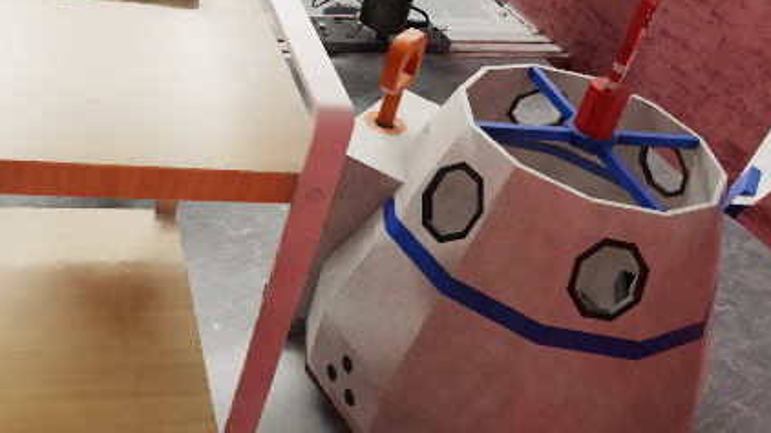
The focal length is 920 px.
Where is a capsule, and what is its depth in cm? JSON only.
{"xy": [581, 388], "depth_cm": 55.9}
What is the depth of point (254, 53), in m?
0.359
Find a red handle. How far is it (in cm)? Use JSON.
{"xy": [596, 108], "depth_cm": 58.5}
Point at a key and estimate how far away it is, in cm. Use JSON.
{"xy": [401, 52], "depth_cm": 62.7}
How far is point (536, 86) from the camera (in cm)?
68.9
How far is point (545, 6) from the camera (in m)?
1.393
